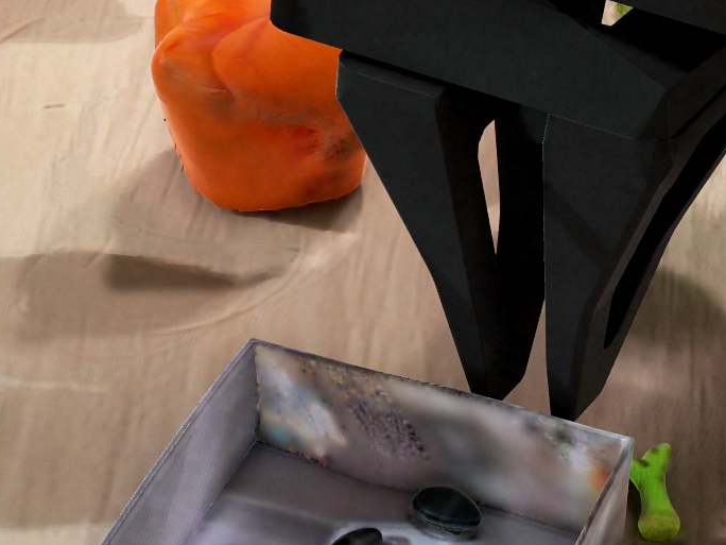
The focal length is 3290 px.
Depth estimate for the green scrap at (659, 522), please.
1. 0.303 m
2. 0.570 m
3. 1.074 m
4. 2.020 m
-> 2. 0.570 m
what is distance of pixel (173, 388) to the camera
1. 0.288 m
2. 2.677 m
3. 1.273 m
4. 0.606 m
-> 4. 0.606 m
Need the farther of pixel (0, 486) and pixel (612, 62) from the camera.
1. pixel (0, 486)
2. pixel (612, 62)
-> 1. pixel (0, 486)
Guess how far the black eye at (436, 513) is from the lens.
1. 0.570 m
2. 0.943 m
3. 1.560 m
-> 1. 0.570 m
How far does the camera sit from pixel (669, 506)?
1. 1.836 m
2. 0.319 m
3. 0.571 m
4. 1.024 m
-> 3. 0.571 m
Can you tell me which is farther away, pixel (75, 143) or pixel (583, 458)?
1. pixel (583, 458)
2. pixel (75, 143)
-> 2. pixel (75, 143)
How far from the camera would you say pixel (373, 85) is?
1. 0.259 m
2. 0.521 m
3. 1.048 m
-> 2. 0.521 m
